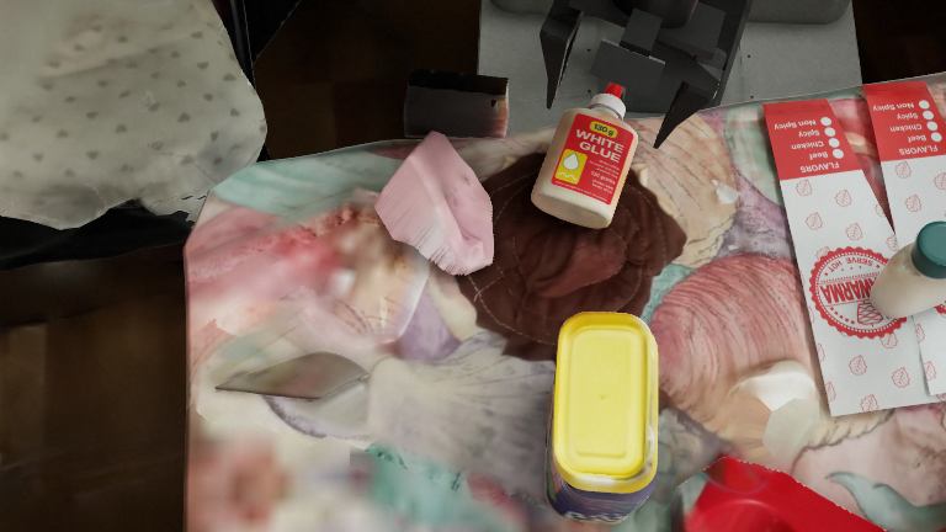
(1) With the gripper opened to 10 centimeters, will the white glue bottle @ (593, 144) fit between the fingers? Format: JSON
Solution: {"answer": true}
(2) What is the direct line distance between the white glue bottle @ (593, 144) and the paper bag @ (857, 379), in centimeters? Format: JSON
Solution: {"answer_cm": 25.9}
